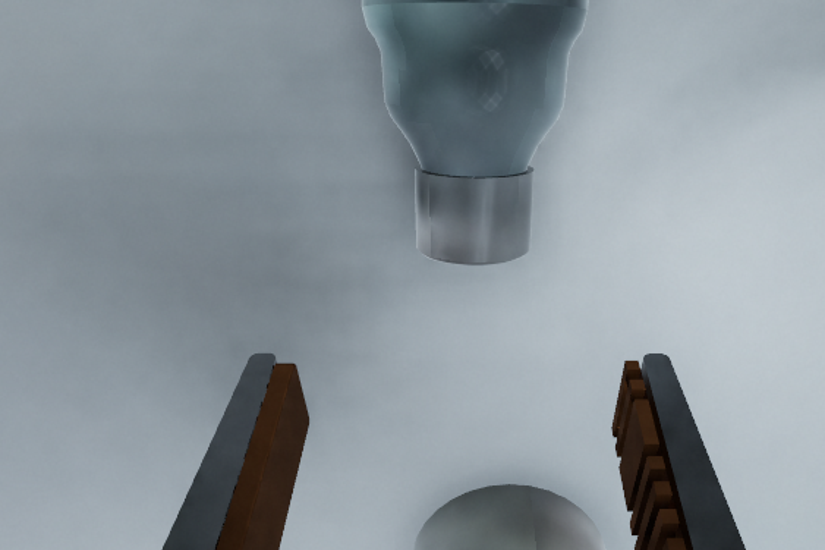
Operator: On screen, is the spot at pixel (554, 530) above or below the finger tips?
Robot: below
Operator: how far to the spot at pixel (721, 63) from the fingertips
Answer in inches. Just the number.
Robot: 4.1
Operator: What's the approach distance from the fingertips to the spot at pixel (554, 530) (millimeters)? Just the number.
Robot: 25
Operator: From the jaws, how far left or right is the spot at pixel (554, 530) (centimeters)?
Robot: right 2.3
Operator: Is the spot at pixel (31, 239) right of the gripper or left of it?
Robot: left
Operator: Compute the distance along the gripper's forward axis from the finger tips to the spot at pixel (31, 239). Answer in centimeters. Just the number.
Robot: 7.1
